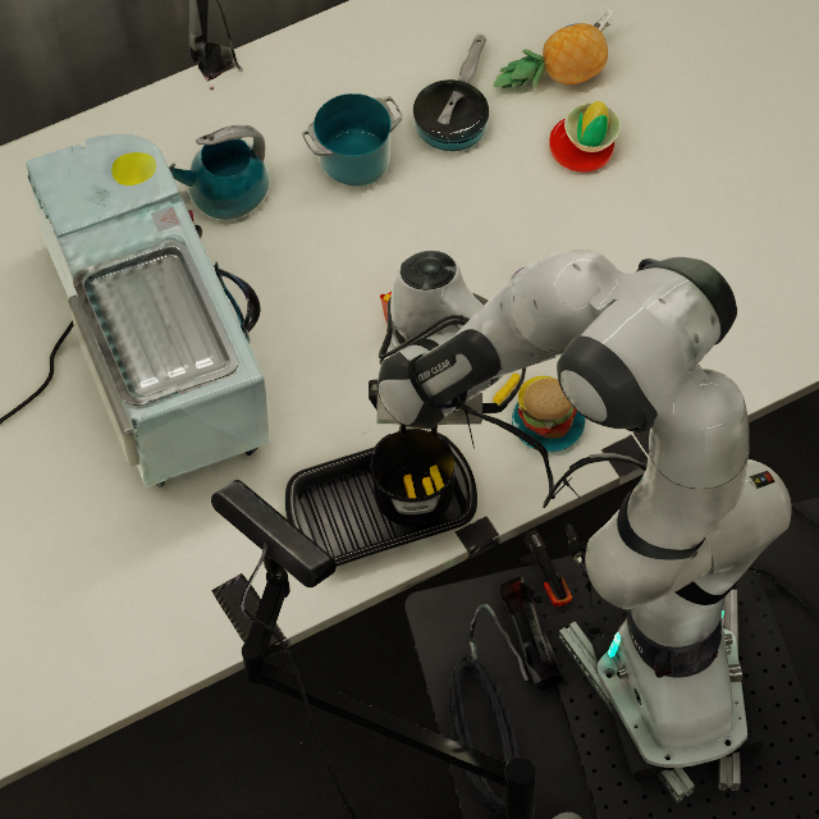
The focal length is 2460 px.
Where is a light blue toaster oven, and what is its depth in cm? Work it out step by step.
Position in the image: (115, 187)
Endpoints: (101, 135), (219, 461)
Apparent span = sqrt((219 - 101)^2 + (461 - 135)^2) = 347 px
Physical span: about 48.5 cm
Distance = focal length * physical span / apparent span = 2460 * 48.5 / 347 = 343.8 cm
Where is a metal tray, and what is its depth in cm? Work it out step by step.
Position in the image: (141, 296)
Endpoints: (99, 345), (209, 298)
Apparent span = sqrt((209 - 99)^2 + (345 - 298)^2) = 120 px
Physical span: about 15.9 cm
Distance = focal length * physical span / apparent span = 2460 * 15.9 / 120 = 325.9 cm
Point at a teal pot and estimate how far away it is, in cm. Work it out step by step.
Position in the image: (335, 132)
Endpoints: (336, 180), (361, 93)
Apparent span = sqrt((361 - 336)^2 + (180 - 93)^2) = 91 px
Physical span: about 13.2 cm
Distance = focal length * physical span / apparent span = 2460 * 13.2 / 91 = 356.8 cm
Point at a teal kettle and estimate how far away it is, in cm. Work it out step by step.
Position in the image: (227, 177)
Endpoints: (191, 200), (266, 143)
Apparent span = sqrt((266 - 191)^2 + (200 - 143)^2) = 94 px
Physical span: about 13.8 cm
Distance = focal length * physical span / apparent span = 2460 * 13.8 / 94 = 361.1 cm
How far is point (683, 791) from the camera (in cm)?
309.5
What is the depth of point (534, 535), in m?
3.26
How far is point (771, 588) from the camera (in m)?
3.27
